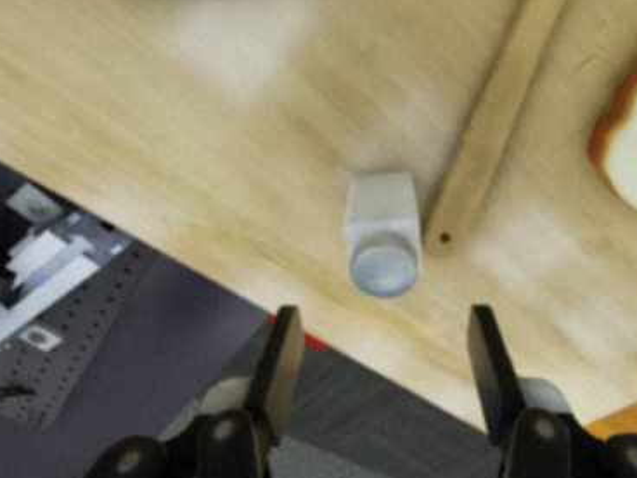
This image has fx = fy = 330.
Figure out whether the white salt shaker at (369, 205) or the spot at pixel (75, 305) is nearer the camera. The white salt shaker at (369, 205)
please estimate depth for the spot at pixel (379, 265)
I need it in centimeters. 13.7cm
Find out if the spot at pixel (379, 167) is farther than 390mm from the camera No
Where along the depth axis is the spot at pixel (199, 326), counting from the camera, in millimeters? 431mm
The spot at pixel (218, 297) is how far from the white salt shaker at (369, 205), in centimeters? 28.3cm
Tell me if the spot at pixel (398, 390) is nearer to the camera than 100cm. No
